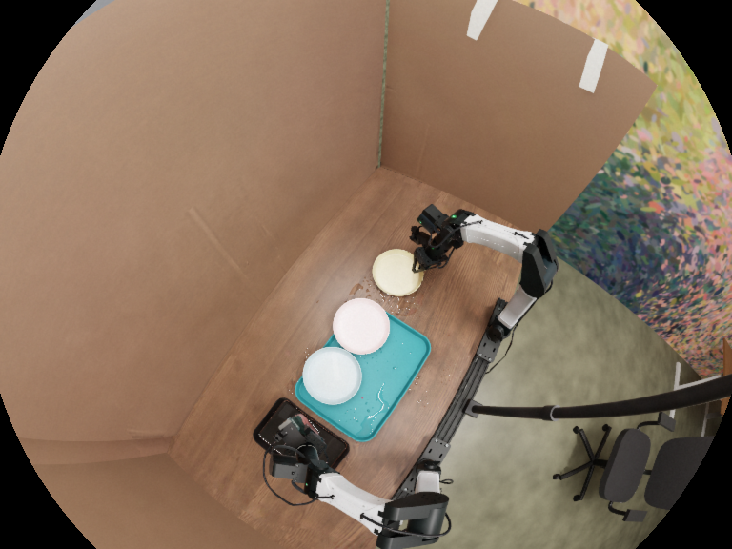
**Question:** Report the point-to-point distance between the pale pink plate at pixel (357, 331) and the teal tray at pixel (394, 371). [inches]
**Answer:** around 6.9in

**Question:** does the pale yellow plate at pixel (393, 269) sit closer to the lens than the light blue plate at pixel (343, 376) does
**Answer:** no

**Question:** Is the pale pink plate at pixel (357, 331) at less than 77in from the camera?
**Answer:** yes

**Question:** is the spot at (87, 314) nearer to camera compared to the teal tray at pixel (394, 371)
**Answer:** yes

